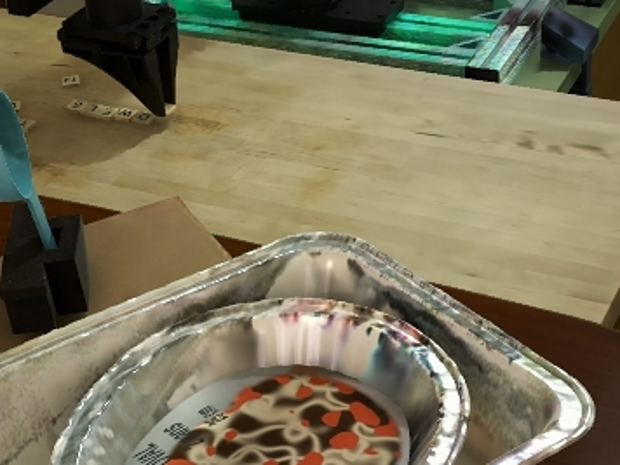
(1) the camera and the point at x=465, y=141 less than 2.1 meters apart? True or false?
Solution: true
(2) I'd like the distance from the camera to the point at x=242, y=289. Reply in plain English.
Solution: The range from the camera to the point at x=242, y=289 is 0.90 meters.
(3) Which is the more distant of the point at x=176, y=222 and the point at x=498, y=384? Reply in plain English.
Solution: Between the point at x=176, y=222 and the point at x=498, y=384, the one lying at greater depth is the point at x=176, y=222.
